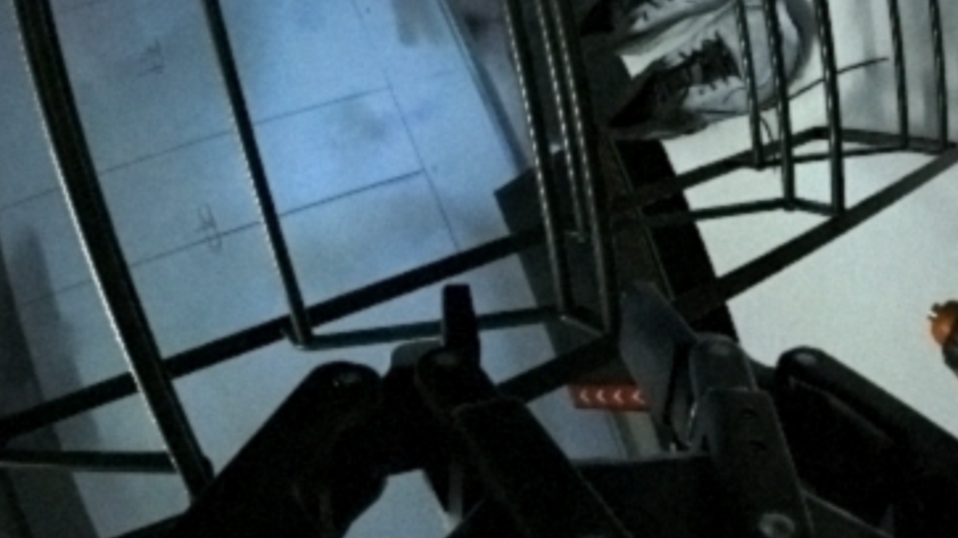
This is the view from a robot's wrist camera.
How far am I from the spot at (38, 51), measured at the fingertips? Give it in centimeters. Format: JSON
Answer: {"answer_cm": 17.5}
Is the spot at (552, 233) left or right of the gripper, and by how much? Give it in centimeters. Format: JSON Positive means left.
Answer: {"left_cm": -3.3}
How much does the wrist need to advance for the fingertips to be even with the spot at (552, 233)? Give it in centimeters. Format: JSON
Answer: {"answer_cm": 14.5}
